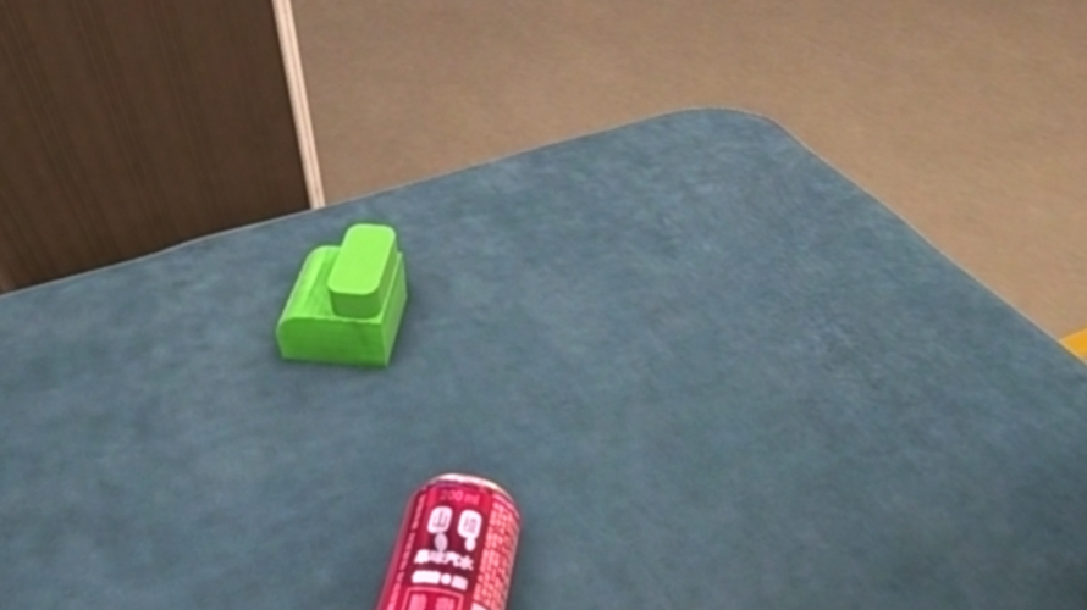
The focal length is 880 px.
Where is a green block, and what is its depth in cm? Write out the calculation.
Position in the image: (353, 299)
Opposite edges: (336, 363), (349, 228)
Apparent size = √((349 − 336)² + (363 − 228)²) = 136 px
True size ≈ 7.9 cm
Depth = focal length × true size ÷ apparent size = 880 × 7.9 ÷ 136 = 51.1 cm
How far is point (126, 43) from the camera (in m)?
1.13
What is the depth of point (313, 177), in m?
1.43
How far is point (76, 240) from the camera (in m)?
1.25
